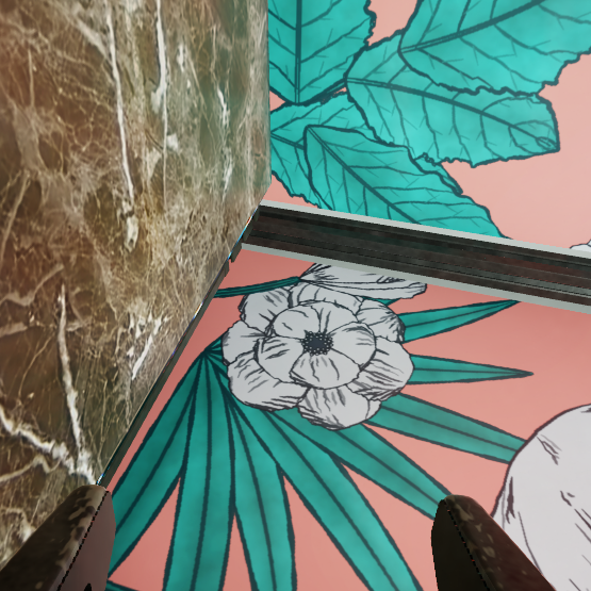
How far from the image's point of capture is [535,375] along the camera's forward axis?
1.515 feet

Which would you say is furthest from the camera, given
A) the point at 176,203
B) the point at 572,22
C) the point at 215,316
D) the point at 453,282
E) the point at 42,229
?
the point at 453,282

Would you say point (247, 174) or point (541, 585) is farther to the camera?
point (247, 174)

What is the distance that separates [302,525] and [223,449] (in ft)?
0.250

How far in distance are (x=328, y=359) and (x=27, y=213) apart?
30.7 centimetres

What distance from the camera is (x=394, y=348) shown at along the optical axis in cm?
47.9

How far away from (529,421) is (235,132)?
0.961 ft

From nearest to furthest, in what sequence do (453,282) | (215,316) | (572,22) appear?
1. (572,22)
2. (215,316)
3. (453,282)

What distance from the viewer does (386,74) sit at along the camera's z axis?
0.454m

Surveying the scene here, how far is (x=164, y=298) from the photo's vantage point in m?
0.324

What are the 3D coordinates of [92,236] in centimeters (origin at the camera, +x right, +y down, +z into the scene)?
(-8.5, -2.4, 24.0)

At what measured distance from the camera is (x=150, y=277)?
302 mm

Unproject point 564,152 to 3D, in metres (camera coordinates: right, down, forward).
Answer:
(0.211, -0.112, 0.460)

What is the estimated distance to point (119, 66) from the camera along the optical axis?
0.235m

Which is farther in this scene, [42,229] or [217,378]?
[217,378]

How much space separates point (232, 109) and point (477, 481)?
293mm

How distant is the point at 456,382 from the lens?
0.454 metres

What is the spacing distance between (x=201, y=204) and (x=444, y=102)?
0.226 meters

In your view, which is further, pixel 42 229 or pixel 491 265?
pixel 491 265

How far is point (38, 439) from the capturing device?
0.231 meters

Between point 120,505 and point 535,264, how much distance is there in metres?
0.380

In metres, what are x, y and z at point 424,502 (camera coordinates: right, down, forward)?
(0.083, 0.133, 0.380)

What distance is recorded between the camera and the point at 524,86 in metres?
0.436
